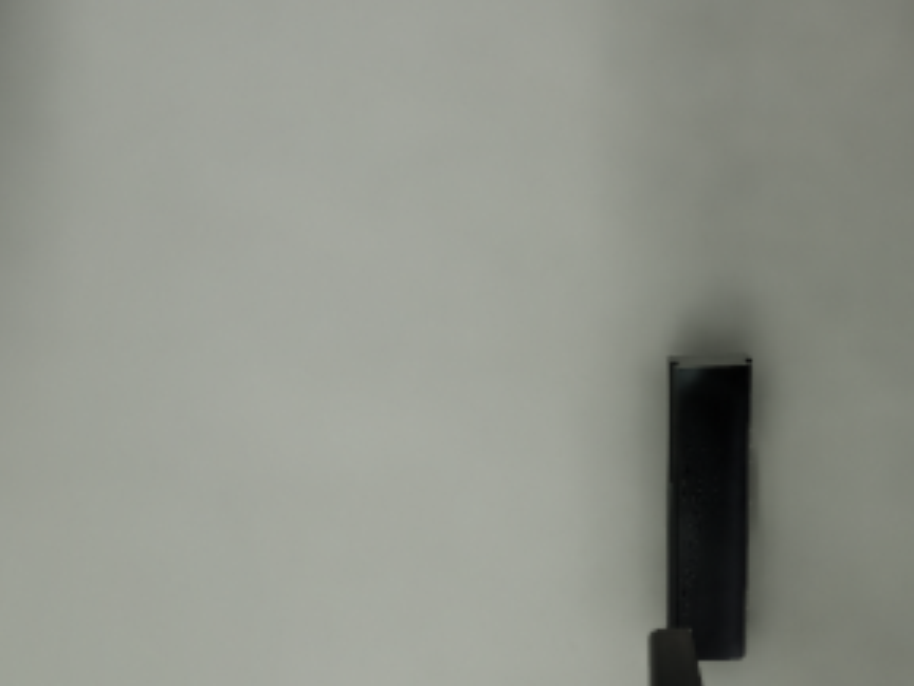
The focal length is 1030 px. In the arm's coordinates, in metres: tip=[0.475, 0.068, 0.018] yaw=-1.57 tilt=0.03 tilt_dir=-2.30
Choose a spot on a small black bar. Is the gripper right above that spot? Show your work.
Small black bar: pixel (715, 443)
Spot straight below the gripper: (755, 521)
Offset right in the image: about -0.010 m
Offset up in the image: about 0.024 m
Image right, in the arm's axes = (cos(yaw), sin(yaw)) = (cos(-1.57), sin(-1.57)) = (0.001, -1.000)
Image up, in the arm's axes = (-sin(yaw), cos(yaw)) = (1.000, 0.001)
Move = offset right * image right + offset up * image up = -0.010 * (0.001, -1.000) + 0.024 * (1.000, 0.001) = (0.024, 0.010) m
New position = tip + move = (0.475, 0.068) + (0.024, 0.010) = (0.499, 0.078) m
Distance to move = sqrt(0.024^2 + 0.010^2) = 0.026 m
Lined up (within 0.02 m)? 0.026 >= 0.02, so no
